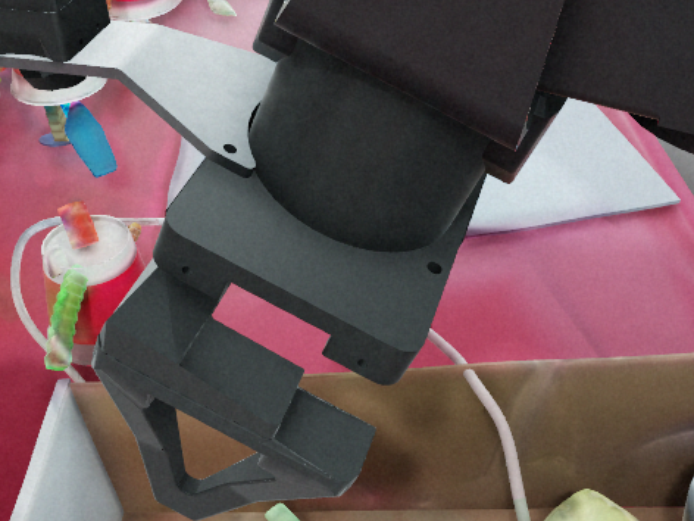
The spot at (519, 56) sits 20 centimetres from the camera.
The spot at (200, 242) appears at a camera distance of 23 centimetres.
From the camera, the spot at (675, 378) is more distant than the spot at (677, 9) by 32 centimetres.
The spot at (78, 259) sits 63 centimetres from the camera.
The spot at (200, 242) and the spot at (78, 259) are 42 centimetres apart.
